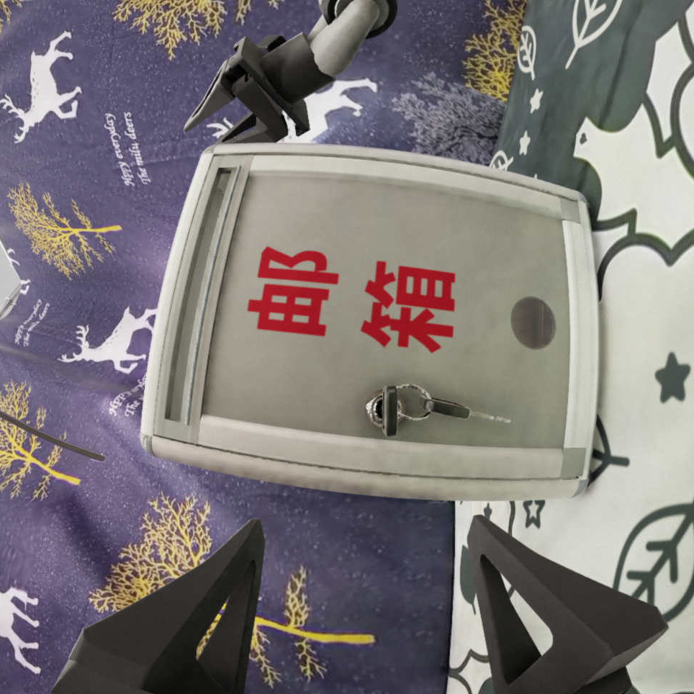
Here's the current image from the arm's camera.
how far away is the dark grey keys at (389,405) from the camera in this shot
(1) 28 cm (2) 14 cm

(2)

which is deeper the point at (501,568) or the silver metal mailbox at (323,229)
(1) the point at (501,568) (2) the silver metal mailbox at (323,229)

(2)

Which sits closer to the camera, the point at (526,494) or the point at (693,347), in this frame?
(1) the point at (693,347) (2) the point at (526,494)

(1)

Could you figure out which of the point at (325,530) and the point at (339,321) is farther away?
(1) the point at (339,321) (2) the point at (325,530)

(2)

